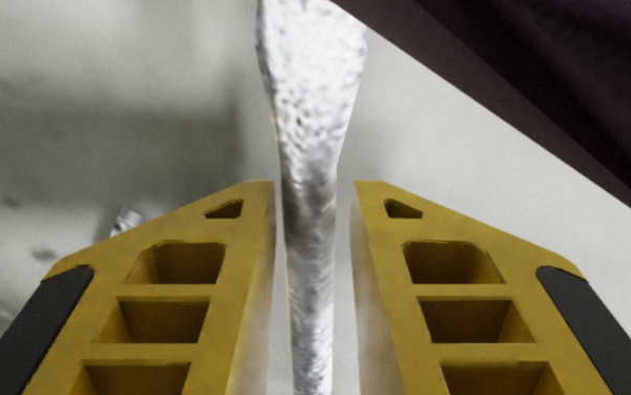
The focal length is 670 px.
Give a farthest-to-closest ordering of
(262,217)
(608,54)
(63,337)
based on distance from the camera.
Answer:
(262,217) > (63,337) > (608,54)

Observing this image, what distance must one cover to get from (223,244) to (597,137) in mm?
69

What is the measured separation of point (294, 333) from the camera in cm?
13.6

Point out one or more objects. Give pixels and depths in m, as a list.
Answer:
- grey steel chisel (328, 71): 0.090 m

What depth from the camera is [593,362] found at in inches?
2.74

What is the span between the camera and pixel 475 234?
0.302 ft

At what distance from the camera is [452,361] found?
0.070 meters

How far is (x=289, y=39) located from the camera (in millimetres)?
89

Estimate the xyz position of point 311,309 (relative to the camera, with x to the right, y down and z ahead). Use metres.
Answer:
(-0.001, 0.021, 0.128)

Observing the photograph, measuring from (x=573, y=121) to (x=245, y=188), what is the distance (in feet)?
0.267

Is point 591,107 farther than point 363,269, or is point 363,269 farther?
point 363,269

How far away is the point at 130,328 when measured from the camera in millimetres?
83

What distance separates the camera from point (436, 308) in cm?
8.1

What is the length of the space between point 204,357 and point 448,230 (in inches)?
1.55

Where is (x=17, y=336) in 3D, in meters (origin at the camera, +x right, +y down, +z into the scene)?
(-0.031, 0.014, 0.073)

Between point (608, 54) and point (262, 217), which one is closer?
point (608, 54)

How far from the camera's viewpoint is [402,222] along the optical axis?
9.5 centimetres

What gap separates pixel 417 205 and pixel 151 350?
0.045m
